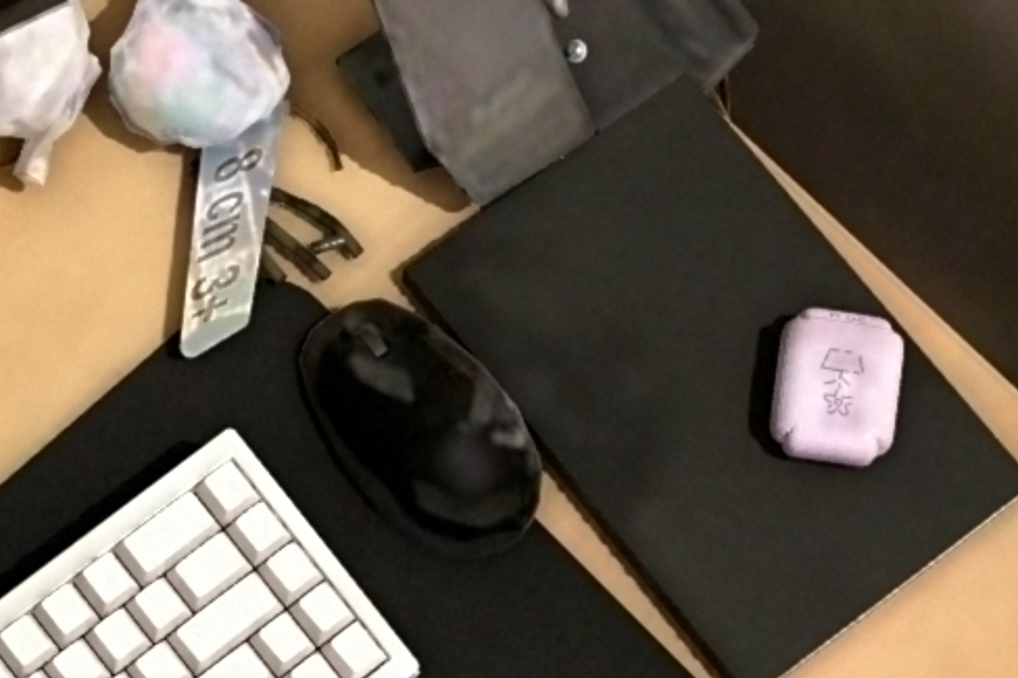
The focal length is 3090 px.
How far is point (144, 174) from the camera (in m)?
1.236
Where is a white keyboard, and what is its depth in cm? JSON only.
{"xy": [226, 635], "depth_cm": 114.1}
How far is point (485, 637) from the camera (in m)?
1.178
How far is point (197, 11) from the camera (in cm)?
120.6
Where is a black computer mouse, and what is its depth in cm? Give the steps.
Pixel: (457, 474)
Edges: (331, 313), (514, 542)
Apparent size = √((514 - 331)² + (542 - 313)²) = 293 px
Actual size ≈ 11.4 cm
Distance = focal length × actual size / apparent size = 3090 × 11.4 / 293 = 120.2 cm
